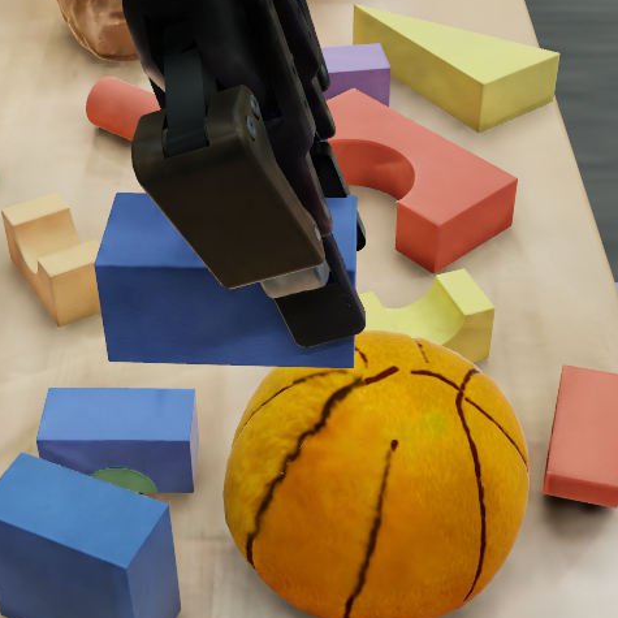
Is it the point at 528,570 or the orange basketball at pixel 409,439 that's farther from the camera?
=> The point at 528,570.
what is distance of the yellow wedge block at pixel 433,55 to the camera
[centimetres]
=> 88.2 cm.
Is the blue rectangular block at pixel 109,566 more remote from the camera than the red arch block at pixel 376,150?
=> No.
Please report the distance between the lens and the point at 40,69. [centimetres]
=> 94.4 cm.
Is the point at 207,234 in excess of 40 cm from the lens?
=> No.
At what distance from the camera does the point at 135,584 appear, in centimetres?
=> 51.0 cm.
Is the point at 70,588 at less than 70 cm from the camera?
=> Yes.
